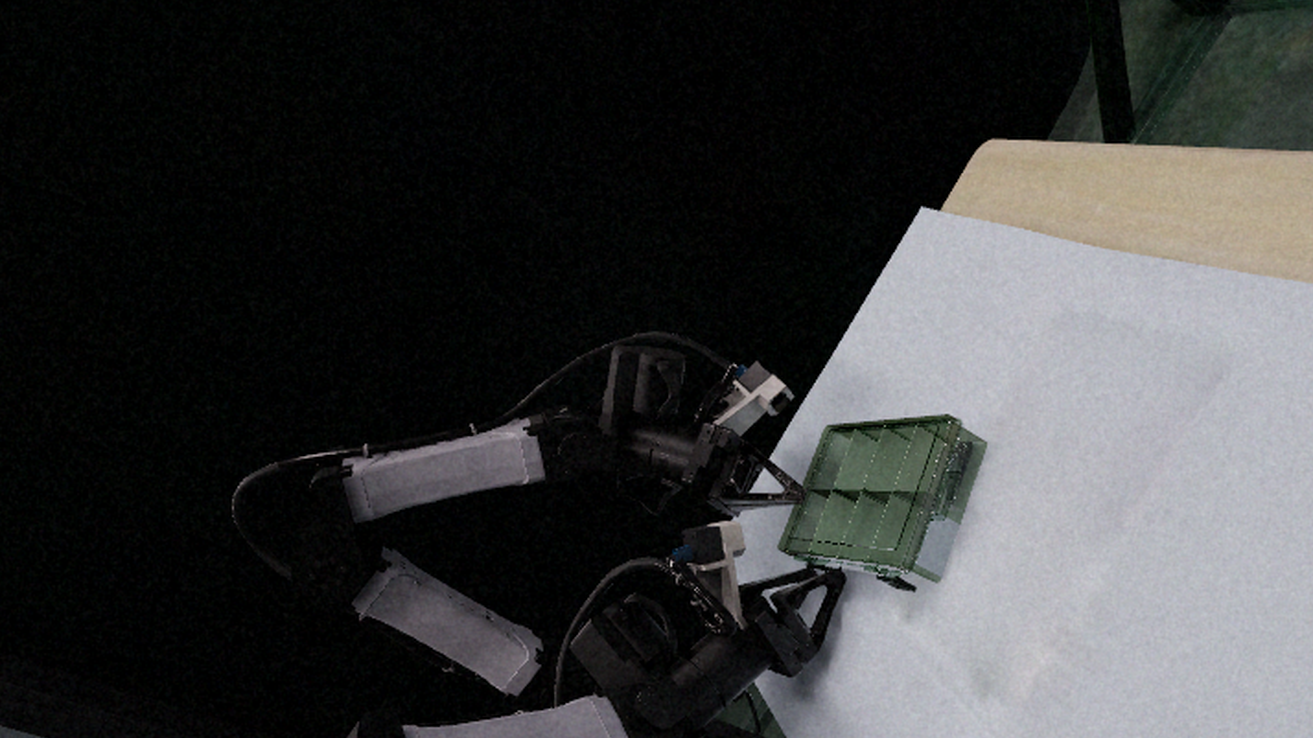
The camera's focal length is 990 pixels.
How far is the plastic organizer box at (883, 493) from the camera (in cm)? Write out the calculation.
True span: about 13.7 cm
Endpoints: (857, 570), (909, 417)
Span in pixels = sqrt((909 - 857)^2 + (570 - 417)^2) = 162 px
Depth = focal length * true span / span in pixels = 990 * 13.7 / 162 = 83.7 cm
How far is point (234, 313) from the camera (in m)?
1.69
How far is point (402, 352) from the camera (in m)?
1.75
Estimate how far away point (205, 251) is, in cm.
162.9
